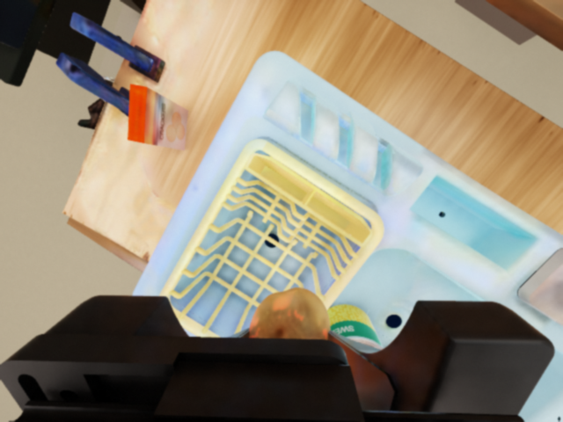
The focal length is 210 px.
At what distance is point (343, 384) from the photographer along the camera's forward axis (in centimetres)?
3.3

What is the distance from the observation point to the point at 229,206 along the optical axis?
17.0cm

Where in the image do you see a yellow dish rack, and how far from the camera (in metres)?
(259,163), 0.183 metres

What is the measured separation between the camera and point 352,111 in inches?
6.08

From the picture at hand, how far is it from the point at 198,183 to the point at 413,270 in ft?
0.78

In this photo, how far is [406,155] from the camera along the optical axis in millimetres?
145

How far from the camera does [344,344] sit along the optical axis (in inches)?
3.95

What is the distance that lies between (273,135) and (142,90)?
11.9 centimetres

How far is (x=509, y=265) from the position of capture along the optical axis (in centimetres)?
16.6

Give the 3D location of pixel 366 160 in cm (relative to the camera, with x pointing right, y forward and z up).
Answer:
(5.8, 14.4, 3.4)

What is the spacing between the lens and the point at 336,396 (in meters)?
0.03

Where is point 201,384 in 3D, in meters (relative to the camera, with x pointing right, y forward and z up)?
(-0.012, 0.033, -0.027)

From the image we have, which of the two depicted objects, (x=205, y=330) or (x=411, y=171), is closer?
(x=411, y=171)

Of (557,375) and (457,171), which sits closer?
(457,171)

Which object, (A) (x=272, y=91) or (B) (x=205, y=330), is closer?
(A) (x=272, y=91)

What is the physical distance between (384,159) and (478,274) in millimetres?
121

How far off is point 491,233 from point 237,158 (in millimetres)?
237

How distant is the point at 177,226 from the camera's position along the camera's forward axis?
18.4cm
